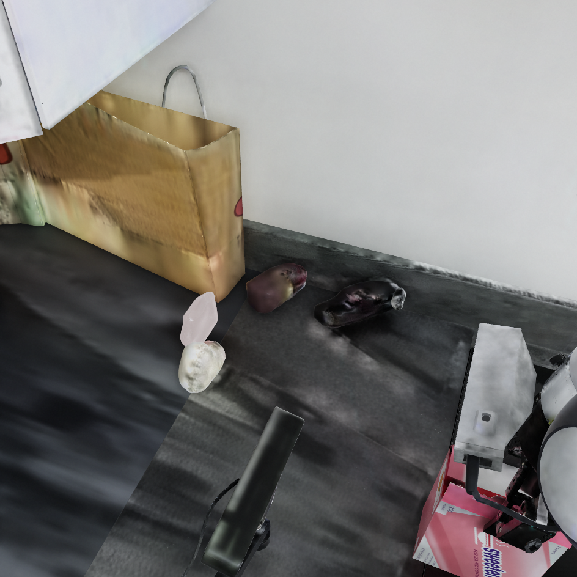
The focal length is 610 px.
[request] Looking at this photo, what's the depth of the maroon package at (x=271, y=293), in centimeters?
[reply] 100
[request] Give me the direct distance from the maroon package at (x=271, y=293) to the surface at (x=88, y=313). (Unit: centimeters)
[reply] 32
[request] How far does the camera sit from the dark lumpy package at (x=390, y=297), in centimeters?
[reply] 99
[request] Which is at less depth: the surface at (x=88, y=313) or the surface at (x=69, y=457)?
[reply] surface at (x=69, y=457)
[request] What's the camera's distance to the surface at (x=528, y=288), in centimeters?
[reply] 95
